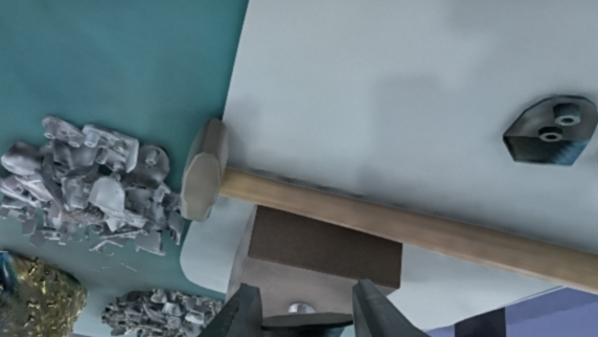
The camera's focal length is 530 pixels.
Checking: how far is the hammer at (198, 196) from my camera right now?
A. 5 inches
B. 32 inches
C. 10 inches
D. 18 inches
C.

Checking: how far is the surface at (221, 277) from my camera right now?
A. 17 inches
B. 28 inches
C. 47 inches
D. 10 inches
A.

Checking: how far is the gray cap at (211, 302) from my camera right now?
A. 10 inches
B. 39 inches
C. 20 inches
D. 5 inches
C.

Checking: how far is the grey cap at (64, 158) from my camera right now?
A. 42 inches
B. 16 inches
C. 10 inches
D. 26 inches
C.

Checking: how far is the surface at (21, 133) from my camera right now?
A. 16 inches
B. 10 inches
B.

Checking: how far is the surface at (33, 88) from my camera right now?
A. 4 inches
B. 9 inches
C. 2 inches
D. 1 inch
B.

How far back from the lens is the surface at (490, 52)?
A. 6 inches
B. 2 inches
C. 3 inches
D. 1 inch
A.

